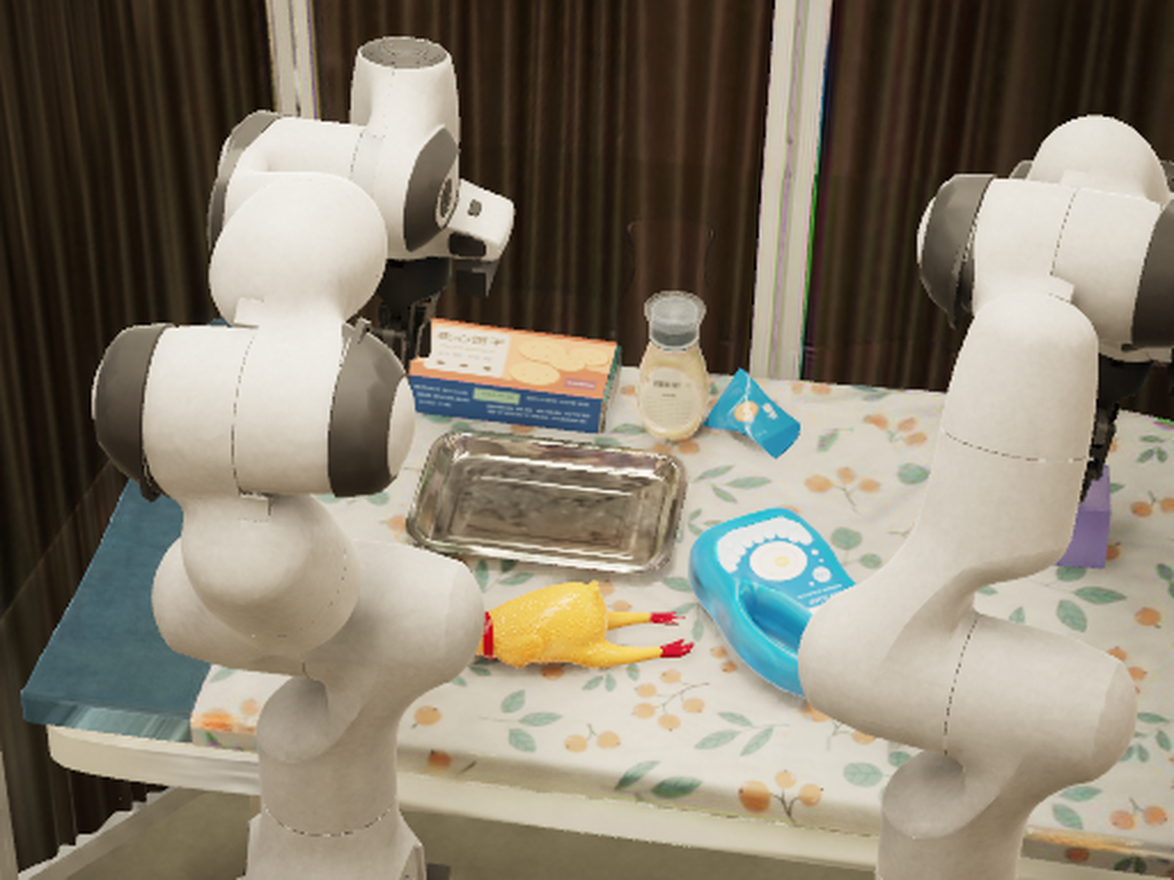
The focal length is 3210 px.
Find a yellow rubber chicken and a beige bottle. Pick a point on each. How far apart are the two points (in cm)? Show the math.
Yellow rubber chicken: at (565, 626), depth ~ 289.2 cm
Beige bottle: at (675, 376), depth ~ 313.1 cm
Offset across the image ~ 25.3 cm
Depth offset = 313.1 - 289.2 = 23.9 cm
Distance = sqrt(offset across the image**2 + depth offset**2) = sqrt(25.3**2 + 23.9**2) = 34.8 cm
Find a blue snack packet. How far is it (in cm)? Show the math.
Position in the image: (771, 431)
Edges: (720, 396), (792, 444)
Size in pixels = sqrt((792 - 720)**2 + (444 - 396)**2) = 87 px
True size ~ 8.9 cm
Depth = focal length * true size / size in pixels = 3210 * 8.9 / 87 = 328.4 cm
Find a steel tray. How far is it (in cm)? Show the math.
Position in the image: (505, 484)
Edges: (417, 485), (680, 517)
Size in pixels = sqrt((680 - 417)**2 + (517 - 485)**2) = 265 px
True size ~ 25.6 cm
Depth = focal length * true size / size in pixels = 3210 * 25.6 / 265 = 310.1 cm
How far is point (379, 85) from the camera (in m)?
2.519
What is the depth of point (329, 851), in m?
2.556
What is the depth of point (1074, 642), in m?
2.373
